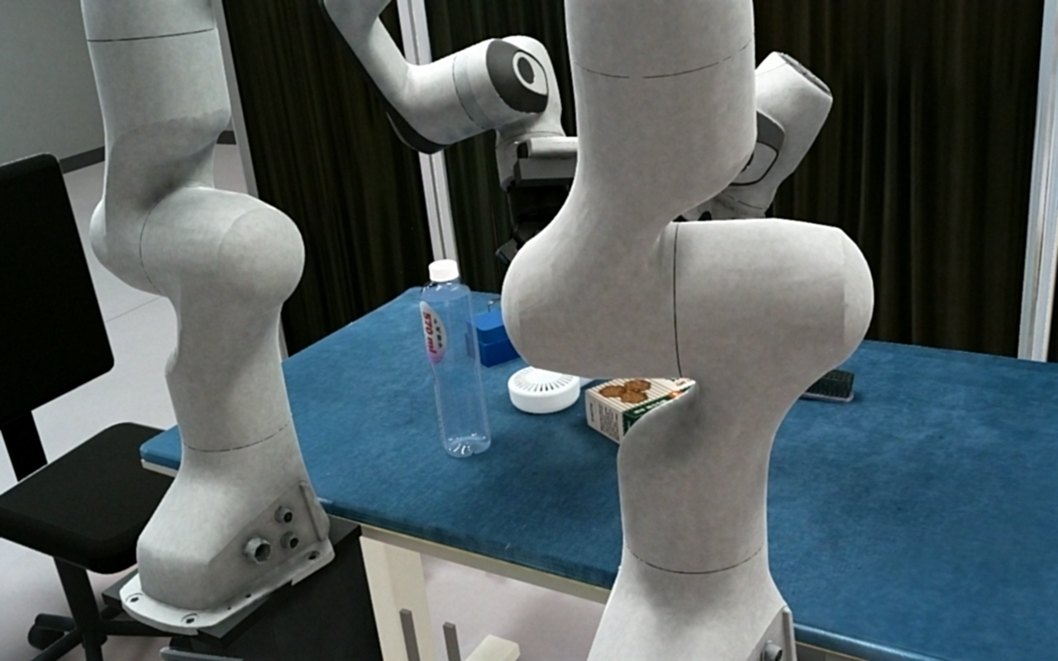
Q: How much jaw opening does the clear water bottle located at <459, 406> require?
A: 0.06 metres.
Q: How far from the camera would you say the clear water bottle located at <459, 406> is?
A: 1.24 metres.
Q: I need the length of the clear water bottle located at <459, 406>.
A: 0.22 metres.
